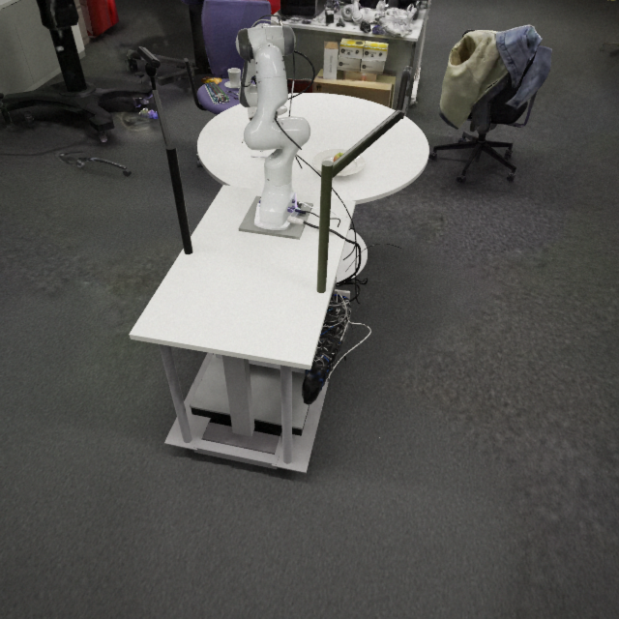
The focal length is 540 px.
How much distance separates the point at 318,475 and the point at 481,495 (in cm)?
66.6

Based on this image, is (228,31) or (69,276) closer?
(69,276)

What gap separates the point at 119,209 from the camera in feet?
11.84

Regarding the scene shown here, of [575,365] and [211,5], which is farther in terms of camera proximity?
[211,5]

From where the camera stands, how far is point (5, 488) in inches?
85.88

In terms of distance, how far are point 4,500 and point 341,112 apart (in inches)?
99.01

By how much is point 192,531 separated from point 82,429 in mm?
714

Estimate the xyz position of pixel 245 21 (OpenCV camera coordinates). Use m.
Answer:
(-0.437, -1.954, 3.661)

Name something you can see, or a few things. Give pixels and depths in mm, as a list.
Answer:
- white yellow box (380, 54): 4093 mm
- jacket (474, 66): 3371 mm
- tall white box (329, 54): 4156 mm

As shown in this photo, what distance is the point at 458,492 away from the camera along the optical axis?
2.20 m

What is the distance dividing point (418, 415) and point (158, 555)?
48.69 inches

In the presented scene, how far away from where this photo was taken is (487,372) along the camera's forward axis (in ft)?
8.74

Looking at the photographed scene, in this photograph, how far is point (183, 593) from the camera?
1912mm

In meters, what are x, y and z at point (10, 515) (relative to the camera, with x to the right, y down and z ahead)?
(-1.168, 0.802, 2.105)

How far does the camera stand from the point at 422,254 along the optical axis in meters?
3.33

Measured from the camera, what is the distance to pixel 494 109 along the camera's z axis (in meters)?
3.66

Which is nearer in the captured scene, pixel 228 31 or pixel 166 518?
pixel 166 518

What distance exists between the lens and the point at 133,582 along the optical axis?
1.94m
